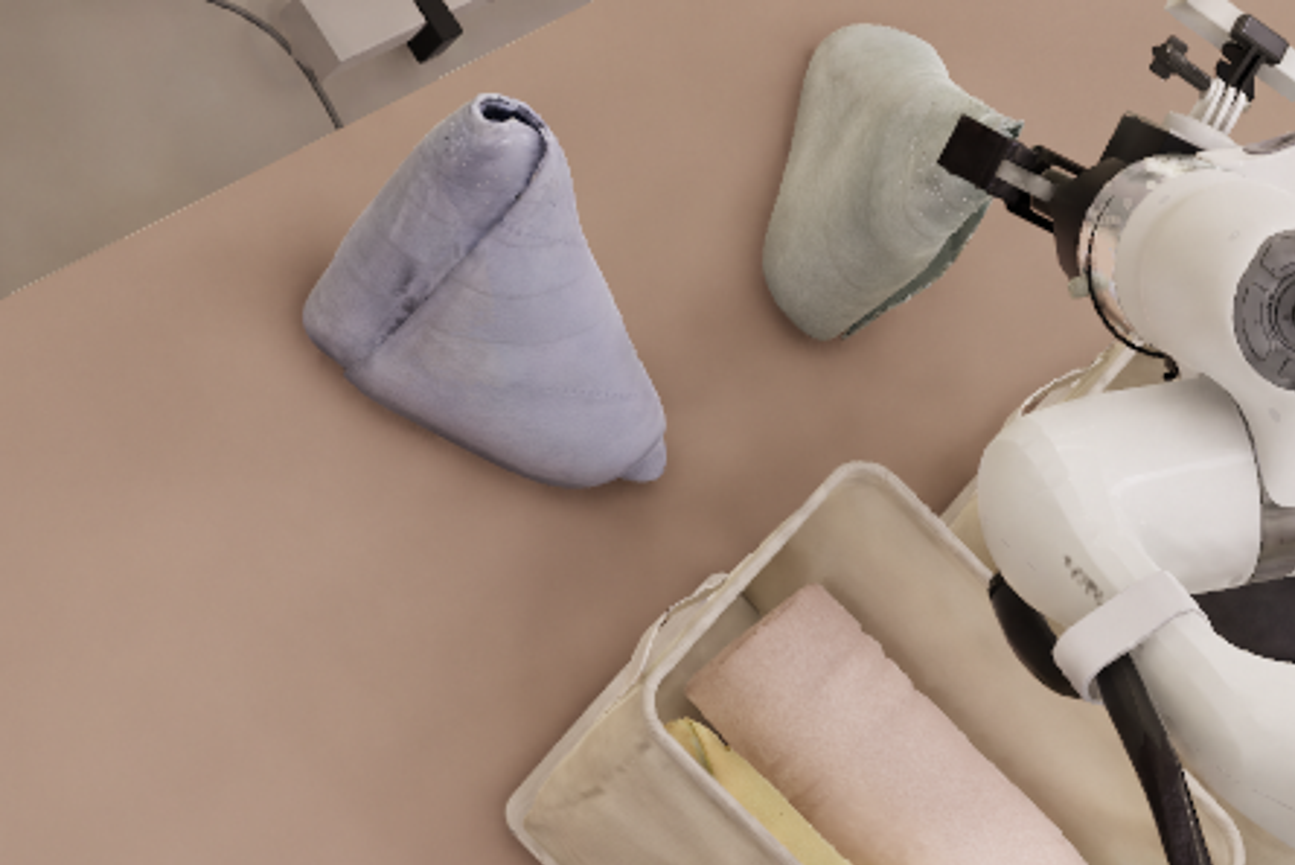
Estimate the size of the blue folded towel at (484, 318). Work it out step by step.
Actual span ≈ 14.0 cm
Endpoints: (343, 373), (602, 273)
Apparent span = √((602 − 343)² + (373 − 273)²) = 278 px
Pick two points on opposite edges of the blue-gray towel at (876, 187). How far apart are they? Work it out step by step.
Actual span ≈ 16.2 cm
Endpoints: (813, 337), (934, 52)
Apparent span = √((934 − 813)² + (337 − 52)²) = 310 px
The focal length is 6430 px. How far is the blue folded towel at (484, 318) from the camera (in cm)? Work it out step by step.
Depth = focal length × actual span / apparent span = 6430 × 14.0 / 278 = 323.8 cm
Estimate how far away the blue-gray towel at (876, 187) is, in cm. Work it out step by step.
Depth = focal length × actual span / apparent span = 6430 × 16.2 / 310 = 336.0 cm
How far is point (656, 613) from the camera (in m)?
3.21
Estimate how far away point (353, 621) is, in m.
3.11
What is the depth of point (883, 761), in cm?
314.7
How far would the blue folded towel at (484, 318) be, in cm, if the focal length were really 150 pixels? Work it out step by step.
Depth = focal length × actual span / apparent span = 150 × 14.0 / 278 = 7.6 cm
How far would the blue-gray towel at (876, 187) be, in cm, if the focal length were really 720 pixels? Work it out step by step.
Depth = focal length × actual span / apparent span = 720 × 16.2 / 310 = 37.6 cm
